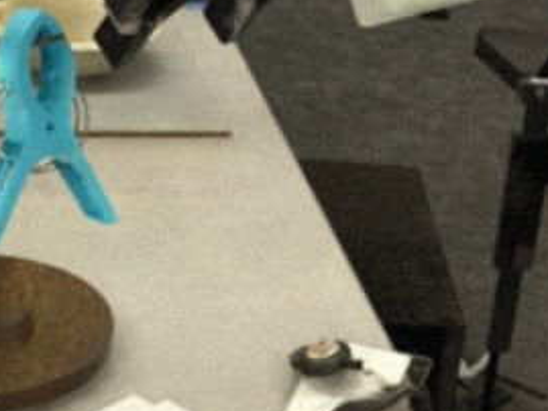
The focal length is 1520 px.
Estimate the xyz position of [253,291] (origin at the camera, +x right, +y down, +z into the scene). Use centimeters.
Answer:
(-1.3, 5.7, 99.6)

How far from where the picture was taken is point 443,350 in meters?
1.747

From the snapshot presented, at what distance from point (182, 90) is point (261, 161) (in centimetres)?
14.2

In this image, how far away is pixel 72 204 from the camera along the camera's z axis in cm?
109.3

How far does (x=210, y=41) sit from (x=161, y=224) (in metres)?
0.413

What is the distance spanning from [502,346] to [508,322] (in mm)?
23

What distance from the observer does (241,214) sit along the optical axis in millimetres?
1103

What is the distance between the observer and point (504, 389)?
2.364 metres

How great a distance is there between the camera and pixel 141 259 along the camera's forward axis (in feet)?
3.360

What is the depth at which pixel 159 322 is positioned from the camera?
948 millimetres

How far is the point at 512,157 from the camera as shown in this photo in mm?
1179

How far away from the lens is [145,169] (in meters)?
1.161

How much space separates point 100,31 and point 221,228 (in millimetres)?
390

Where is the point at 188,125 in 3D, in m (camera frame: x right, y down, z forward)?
(-0.069, -0.065, 1.234)
